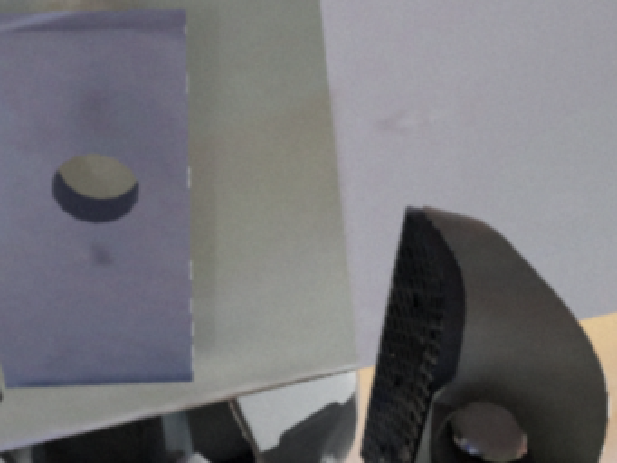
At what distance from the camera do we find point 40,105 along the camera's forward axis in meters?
0.130

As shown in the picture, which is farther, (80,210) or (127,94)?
(80,210)

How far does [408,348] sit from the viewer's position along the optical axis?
0.361 feet

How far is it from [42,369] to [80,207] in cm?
5.4

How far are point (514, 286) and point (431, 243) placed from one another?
0.038ft

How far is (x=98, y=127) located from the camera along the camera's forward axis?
0.444ft

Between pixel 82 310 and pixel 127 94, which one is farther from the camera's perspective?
pixel 82 310

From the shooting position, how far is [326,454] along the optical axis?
0.961 meters

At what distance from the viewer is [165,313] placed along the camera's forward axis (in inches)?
6.79

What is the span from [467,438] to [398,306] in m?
0.033

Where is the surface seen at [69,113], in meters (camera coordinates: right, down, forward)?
(-0.048, -0.024, 0.132)

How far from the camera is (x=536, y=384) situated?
8.8 centimetres

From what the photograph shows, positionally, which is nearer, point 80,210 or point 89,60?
point 89,60

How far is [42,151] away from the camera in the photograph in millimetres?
137

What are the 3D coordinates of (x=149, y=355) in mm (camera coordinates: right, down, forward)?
(-42, 32, 182)

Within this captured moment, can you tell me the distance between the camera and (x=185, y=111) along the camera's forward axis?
5.35 inches

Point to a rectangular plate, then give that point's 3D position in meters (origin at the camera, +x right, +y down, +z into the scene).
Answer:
(44,85), at (-0.051, -0.028, 0.127)

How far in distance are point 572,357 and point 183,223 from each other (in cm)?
9.0
